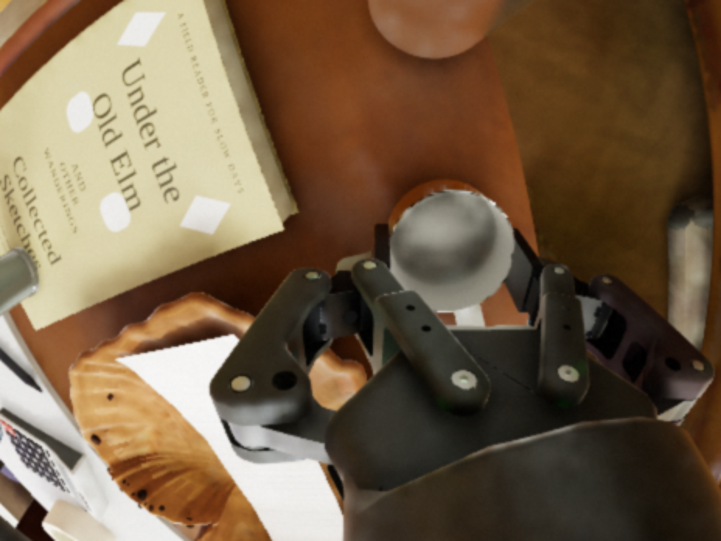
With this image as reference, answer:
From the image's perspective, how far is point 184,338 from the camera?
0.189 m

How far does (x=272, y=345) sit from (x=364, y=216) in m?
0.113

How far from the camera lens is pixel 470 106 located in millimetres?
169

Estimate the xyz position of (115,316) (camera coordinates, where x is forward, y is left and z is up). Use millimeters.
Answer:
(226, 169, -32)

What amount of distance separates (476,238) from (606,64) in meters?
0.623

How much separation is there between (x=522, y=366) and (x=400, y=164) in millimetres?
123

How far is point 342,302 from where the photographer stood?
0.397ft

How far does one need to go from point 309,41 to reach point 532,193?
0.568m

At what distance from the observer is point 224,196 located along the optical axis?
6.22 inches

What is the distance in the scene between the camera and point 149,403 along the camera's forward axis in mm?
230

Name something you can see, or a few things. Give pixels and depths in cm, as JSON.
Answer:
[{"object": "pen", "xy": [0, 352], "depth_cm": 23.6}, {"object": "pale yellow book", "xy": [148, 83], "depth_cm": 13.9}, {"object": "grey calculator", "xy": [58, 454], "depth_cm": 26.4}, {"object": "cream masking tape roll", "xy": [67, 523], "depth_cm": 31.2}]

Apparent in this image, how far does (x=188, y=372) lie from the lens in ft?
0.639

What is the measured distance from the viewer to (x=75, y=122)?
0.146 m

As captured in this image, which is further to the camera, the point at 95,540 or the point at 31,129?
the point at 95,540

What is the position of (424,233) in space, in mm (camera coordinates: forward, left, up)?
(179, -31, 17)

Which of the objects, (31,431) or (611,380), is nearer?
(611,380)

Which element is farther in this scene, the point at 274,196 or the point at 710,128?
the point at 710,128

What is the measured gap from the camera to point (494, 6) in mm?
71
